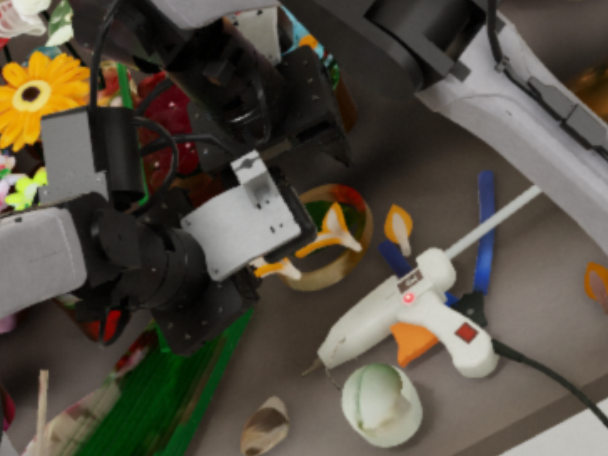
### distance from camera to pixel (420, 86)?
2.04 m

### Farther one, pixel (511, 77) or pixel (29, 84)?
Pixel (29, 84)

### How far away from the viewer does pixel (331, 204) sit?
2.49 m

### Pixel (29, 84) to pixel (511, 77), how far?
0.58 m

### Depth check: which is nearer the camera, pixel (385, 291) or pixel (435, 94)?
Pixel (435, 94)

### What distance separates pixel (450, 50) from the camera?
2.07 m

